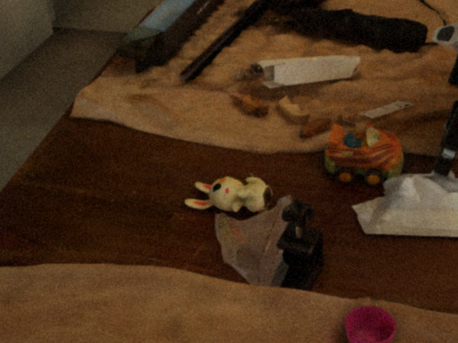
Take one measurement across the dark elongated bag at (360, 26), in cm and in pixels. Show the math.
True size ≈ 28.2 cm
Opposite edges: (287, 12), (425, 39)
Size in the image = √((425 − 287)² + (39 − 12)²) = 141 px
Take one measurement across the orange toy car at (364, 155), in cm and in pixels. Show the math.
True size ≈ 12.4 cm
Opposite edges: (322, 155), (403, 155)
Size in the image = 403 − 322 = 81 px
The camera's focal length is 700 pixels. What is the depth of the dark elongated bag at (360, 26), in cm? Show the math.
Depth = focal length × true size ÷ size in the image = 700 × 28.2 ÷ 141 = 140.0 cm
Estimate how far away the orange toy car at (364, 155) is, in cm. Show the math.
Depth = focal length × true size ÷ size in the image = 700 × 12.4 ÷ 81 = 107.2 cm
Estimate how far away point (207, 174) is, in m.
1.169
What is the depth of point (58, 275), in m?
0.971
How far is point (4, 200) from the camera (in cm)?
117.3
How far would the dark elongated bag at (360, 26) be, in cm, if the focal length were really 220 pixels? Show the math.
Depth = focal length × true size ÷ size in the image = 220 × 28.2 ÷ 141 = 44.0 cm
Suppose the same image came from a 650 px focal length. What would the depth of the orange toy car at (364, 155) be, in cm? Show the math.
Depth = focal length × true size ÷ size in the image = 650 × 12.4 ÷ 81 = 99.5 cm
